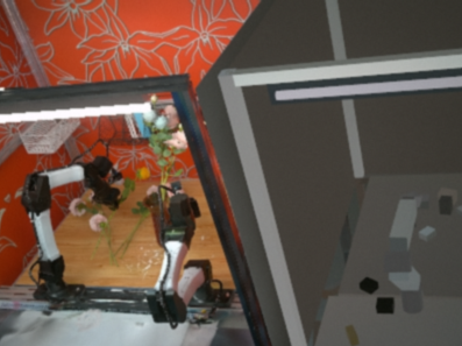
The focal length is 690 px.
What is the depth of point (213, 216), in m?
1.798
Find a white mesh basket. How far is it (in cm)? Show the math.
Position in the image: (57, 134)
Opposite edges: (21, 138), (71, 133)
Apparent size = √((71 - 21)² + (138 - 133)²) = 50 px
Physical size ≈ 21.0 cm
Distance = focal length · physical size / apparent size = 690 · 21.0 / 50 = 289.8 cm
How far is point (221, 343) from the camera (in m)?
2.214
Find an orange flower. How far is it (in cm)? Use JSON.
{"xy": [143, 173], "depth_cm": 287.7}
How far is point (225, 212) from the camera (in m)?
1.780
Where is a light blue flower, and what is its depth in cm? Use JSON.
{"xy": [162, 120], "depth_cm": 246.8}
